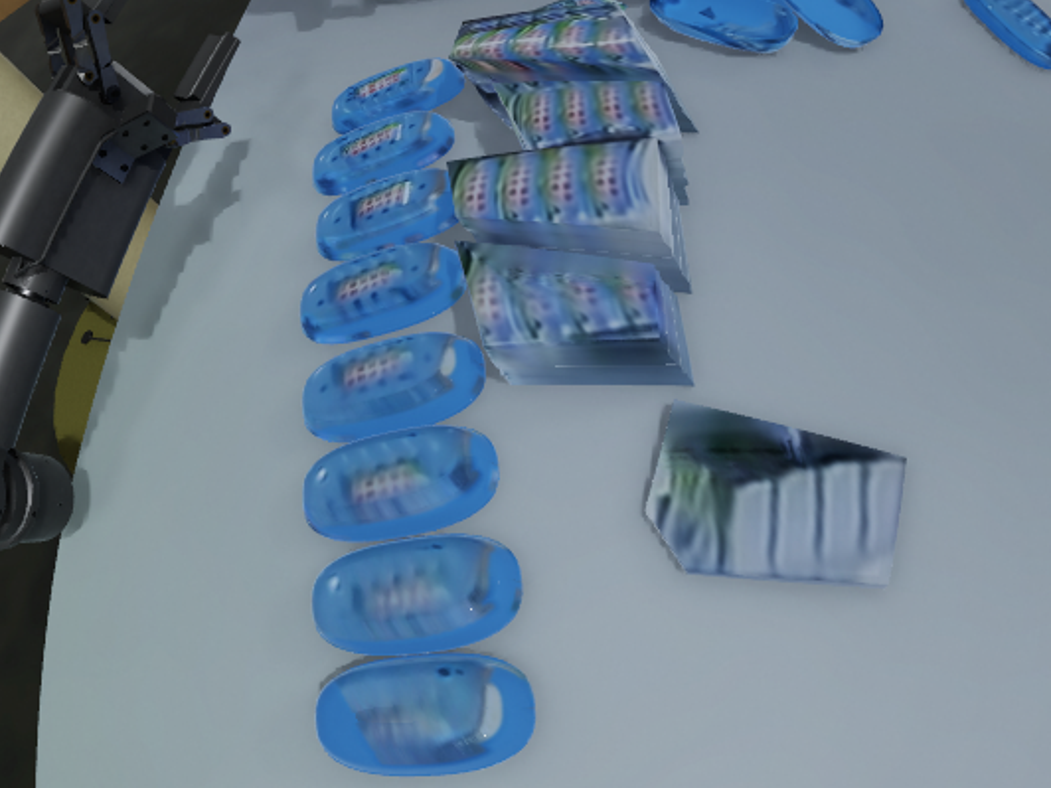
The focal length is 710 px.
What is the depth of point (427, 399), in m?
0.374
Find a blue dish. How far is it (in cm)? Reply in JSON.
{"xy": [443, 698], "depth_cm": 31.0}
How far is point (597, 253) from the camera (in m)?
0.350
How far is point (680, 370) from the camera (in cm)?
32.8
